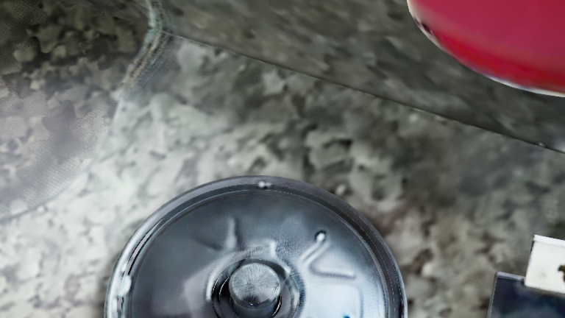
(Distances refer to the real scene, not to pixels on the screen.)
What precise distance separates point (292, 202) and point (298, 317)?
0.06 meters

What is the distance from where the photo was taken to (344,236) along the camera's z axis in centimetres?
95.6

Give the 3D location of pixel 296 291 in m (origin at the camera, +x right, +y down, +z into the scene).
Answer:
(0.006, 0.058, 0.938)

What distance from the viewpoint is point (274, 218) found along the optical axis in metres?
0.96

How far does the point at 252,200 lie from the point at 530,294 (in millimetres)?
134

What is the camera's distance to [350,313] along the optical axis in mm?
935

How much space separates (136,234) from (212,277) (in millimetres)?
45

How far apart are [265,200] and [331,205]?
0.099ft

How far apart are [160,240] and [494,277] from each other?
0.15 meters

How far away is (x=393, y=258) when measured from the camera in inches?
37.56

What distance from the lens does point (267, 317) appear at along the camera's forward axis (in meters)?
0.94

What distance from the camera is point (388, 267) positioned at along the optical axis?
951mm

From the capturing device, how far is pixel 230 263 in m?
0.94

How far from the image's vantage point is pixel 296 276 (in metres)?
0.94

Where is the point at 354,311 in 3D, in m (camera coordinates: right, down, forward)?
(0.032, 0.067, 0.936)

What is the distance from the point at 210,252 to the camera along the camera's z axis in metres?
0.95

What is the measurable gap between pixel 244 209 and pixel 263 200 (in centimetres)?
1.0

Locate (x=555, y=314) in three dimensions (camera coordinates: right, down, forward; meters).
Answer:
(0.119, 0.068, 0.928)
